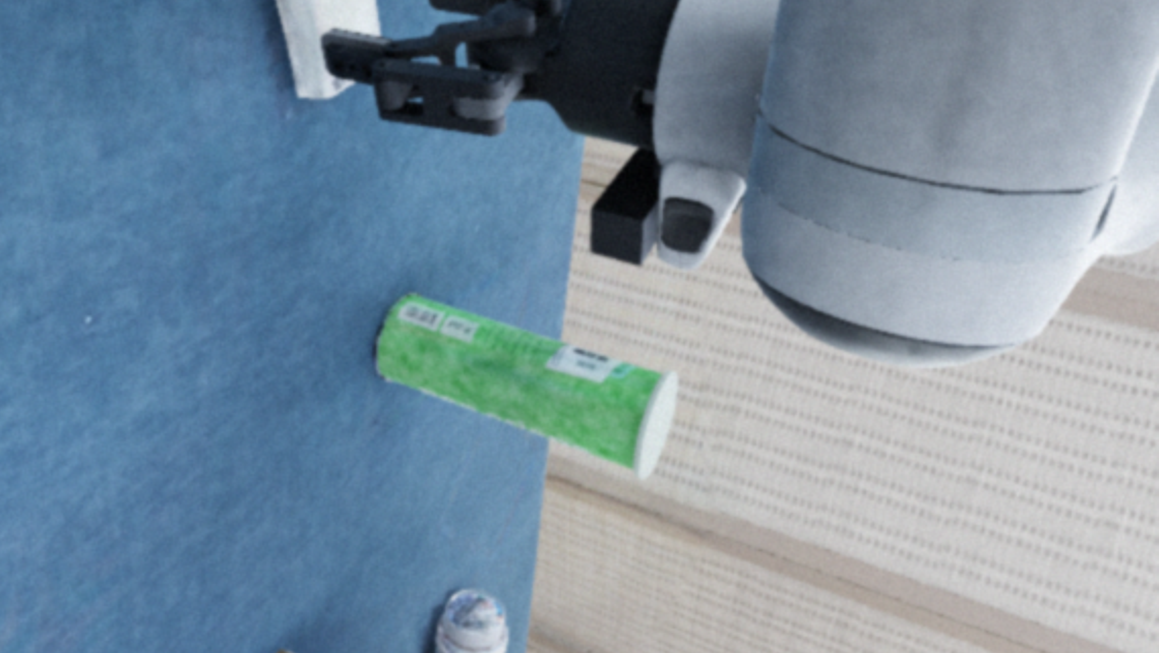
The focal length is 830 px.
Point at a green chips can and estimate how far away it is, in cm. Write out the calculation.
Location: (560, 377)
Opposite edges: (498, 418), (527, 331)
Apparent size = √((527 - 498)² + (418 - 331)²) = 92 px
Physical size ≈ 6.1 cm
Distance from the camera = focal length · physical size / apparent size = 830 · 6.1 / 92 = 55.0 cm
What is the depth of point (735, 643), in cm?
142.6
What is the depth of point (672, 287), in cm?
135.4
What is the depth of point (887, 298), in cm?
22.2
